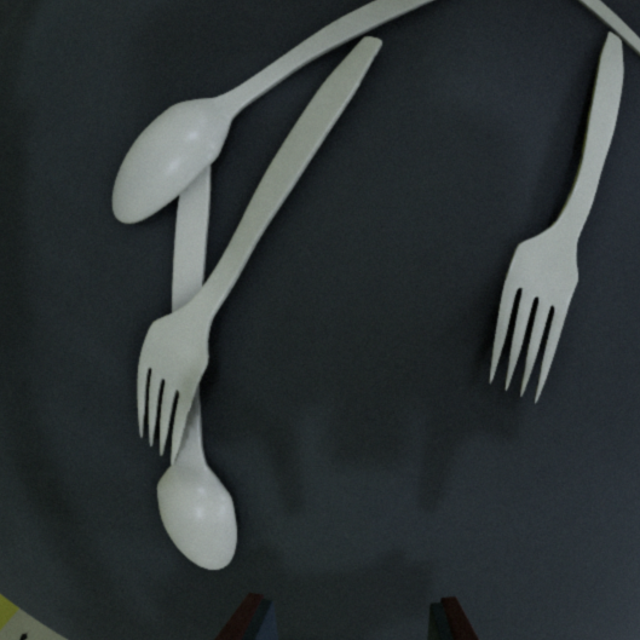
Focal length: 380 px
From the lens, pixel (161,609) is about 14 cm away.
From where the picture was taken, the white plastic spoon seen at (202,536) is about 12 cm away.
In the real scene, the white plastic spoon seen at (202,536) and pixel (161,609) are separated by 8 cm, point to point.
Looking through the camera, pixel (229,545) is about 12 cm away.
Pixel (506,44) is at a depth of 11 cm.
From the viewpoint of this photo, pixel (87,97) is 13 cm away.
The picture puts pixel (289,483) at a depth of 13 cm.
The scene depth at pixel (523,424) is 12 cm.
